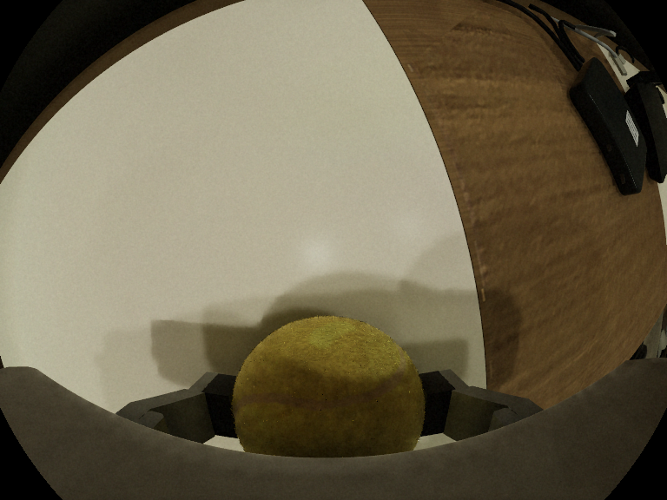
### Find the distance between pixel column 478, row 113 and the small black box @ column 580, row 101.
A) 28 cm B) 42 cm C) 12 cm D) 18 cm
C

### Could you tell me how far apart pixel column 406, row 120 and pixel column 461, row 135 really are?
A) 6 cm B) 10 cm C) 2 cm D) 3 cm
D

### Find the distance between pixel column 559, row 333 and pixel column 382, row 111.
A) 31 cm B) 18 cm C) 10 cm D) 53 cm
B

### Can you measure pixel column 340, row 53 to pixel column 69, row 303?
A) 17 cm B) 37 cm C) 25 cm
C

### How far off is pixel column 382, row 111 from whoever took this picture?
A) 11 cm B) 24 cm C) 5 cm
A

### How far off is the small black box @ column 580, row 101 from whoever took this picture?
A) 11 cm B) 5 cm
A

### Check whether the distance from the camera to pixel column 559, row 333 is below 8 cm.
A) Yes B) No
B

